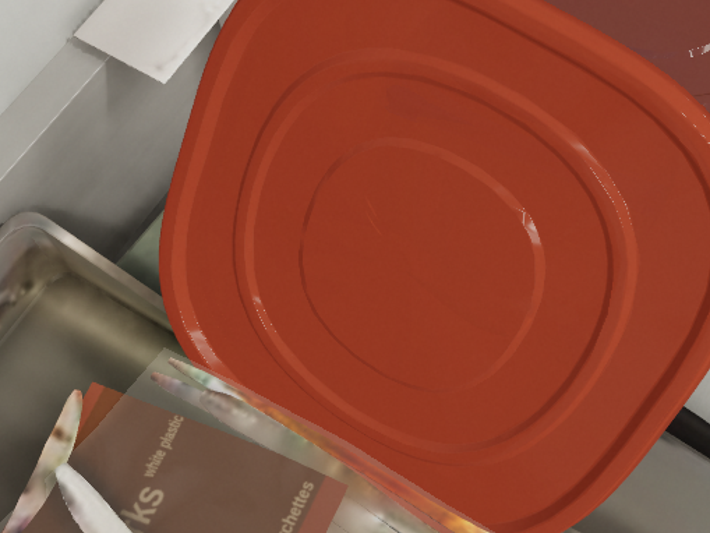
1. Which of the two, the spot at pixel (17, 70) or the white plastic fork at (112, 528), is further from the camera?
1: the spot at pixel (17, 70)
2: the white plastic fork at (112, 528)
1
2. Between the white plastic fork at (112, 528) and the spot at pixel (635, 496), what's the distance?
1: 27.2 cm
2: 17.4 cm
2
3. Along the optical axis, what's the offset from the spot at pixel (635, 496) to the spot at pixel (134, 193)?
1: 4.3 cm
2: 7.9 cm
2
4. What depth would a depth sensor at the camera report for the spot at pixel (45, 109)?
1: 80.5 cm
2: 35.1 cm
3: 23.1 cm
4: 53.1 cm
2
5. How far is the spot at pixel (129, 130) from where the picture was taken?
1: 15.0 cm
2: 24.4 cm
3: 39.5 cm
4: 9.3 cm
3
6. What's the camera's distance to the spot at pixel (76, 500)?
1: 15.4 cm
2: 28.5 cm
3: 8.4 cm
2
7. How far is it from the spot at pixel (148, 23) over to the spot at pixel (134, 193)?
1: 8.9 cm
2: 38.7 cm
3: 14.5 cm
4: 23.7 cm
1
